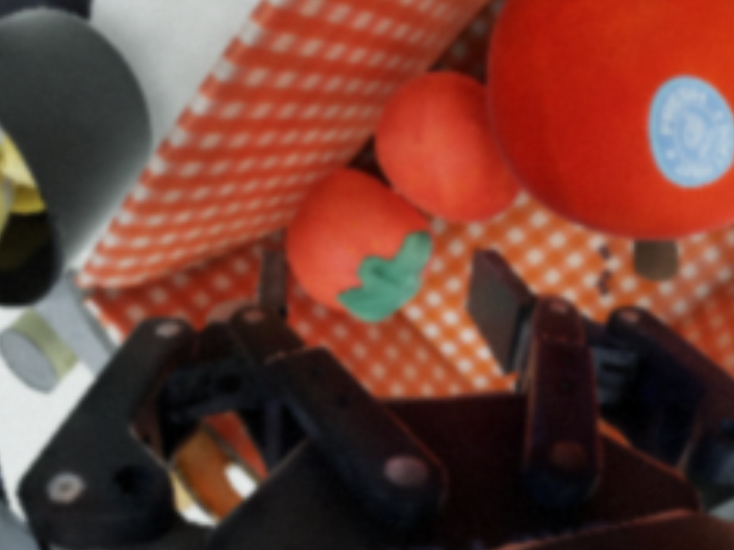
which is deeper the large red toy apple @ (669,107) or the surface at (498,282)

The surface at (498,282)

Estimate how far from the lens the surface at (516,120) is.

0.124 m

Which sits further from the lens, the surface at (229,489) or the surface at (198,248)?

The surface at (198,248)

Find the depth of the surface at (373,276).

0.173 m

